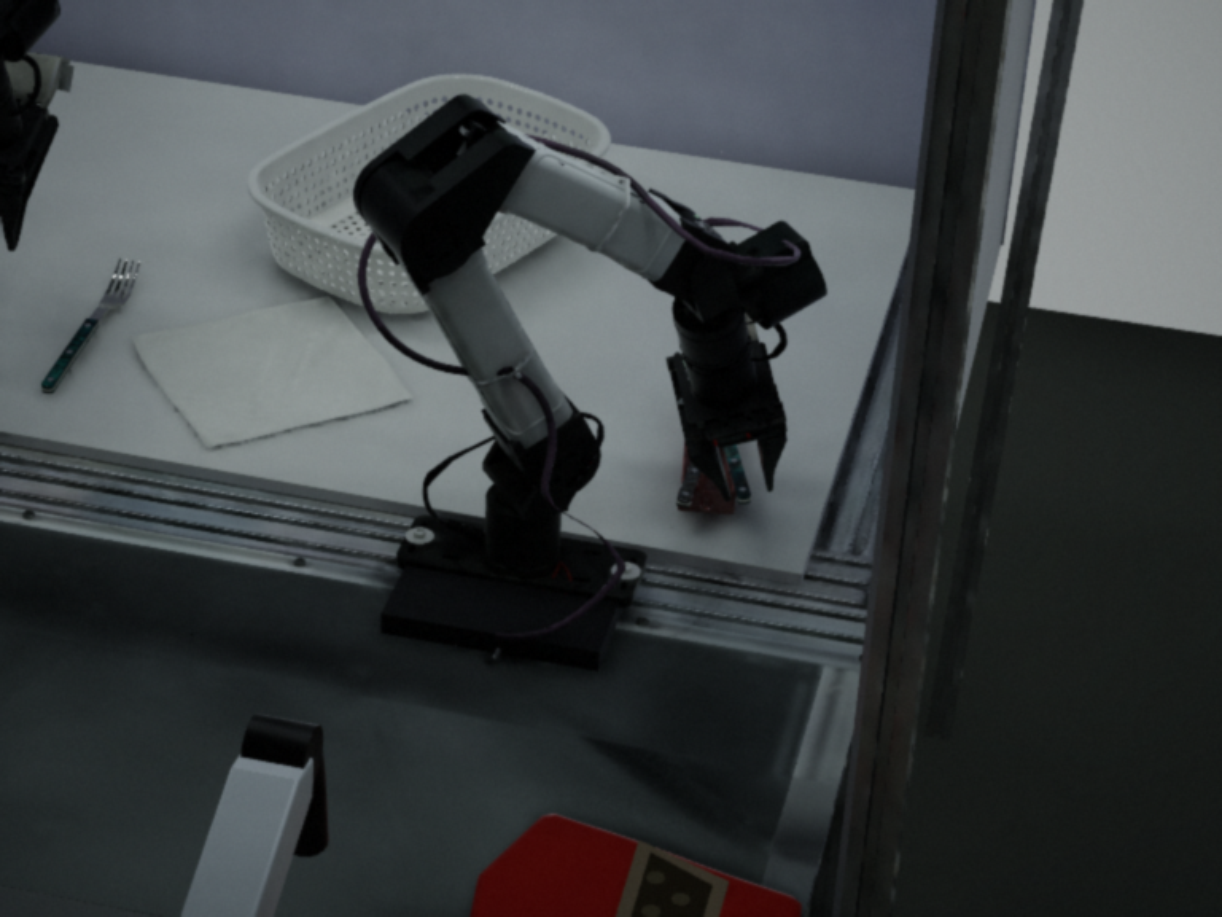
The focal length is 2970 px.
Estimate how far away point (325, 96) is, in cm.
321.0
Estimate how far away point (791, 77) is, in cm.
307.1
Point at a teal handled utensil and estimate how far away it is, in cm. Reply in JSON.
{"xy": [108, 303], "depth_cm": 281.9}
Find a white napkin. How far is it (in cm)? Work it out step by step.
Pixel: (249, 389)
Edges: (165, 393), (375, 348)
Size in pixels = √((375 - 165)² + (393 - 348)²) = 215 px
Actual size ≈ 20.4 cm
Depth = focal length × actual size / size in pixels = 2970 × 20.4 / 215 = 281.8 cm
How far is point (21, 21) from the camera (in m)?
2.580
